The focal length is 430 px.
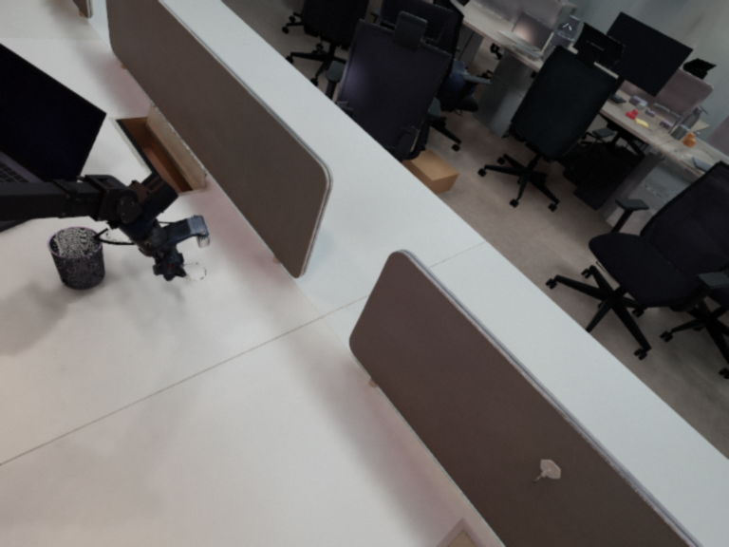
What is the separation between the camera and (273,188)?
38.74 inches

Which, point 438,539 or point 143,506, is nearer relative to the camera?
point 143,506

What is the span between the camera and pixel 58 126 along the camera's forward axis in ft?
3.262

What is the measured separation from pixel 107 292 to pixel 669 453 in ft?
4.479

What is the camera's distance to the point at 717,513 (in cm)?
98.3

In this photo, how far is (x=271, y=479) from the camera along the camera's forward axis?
2.446 feet

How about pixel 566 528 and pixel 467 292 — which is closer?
pixel 566 528

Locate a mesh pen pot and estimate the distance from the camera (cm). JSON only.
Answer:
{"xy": [78, 279], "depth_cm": 85.2}

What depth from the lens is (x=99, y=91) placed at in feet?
4.434

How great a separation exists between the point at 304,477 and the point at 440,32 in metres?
1.913

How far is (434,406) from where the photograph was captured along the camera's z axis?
0.796 meters

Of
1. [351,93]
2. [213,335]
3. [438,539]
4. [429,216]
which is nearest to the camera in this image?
[438,539]

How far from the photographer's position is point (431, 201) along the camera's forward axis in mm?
1510

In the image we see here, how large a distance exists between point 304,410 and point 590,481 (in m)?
0.503

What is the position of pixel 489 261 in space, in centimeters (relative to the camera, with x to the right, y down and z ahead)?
(40.1, -3.8, 137.4)

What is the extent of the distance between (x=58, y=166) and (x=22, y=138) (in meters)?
0.125

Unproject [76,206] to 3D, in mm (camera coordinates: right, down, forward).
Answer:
(-434, -101, 645)

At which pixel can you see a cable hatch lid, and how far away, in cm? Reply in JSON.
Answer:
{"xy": [169, 142], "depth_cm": 127.2}

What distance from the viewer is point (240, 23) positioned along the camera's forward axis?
6.794ft
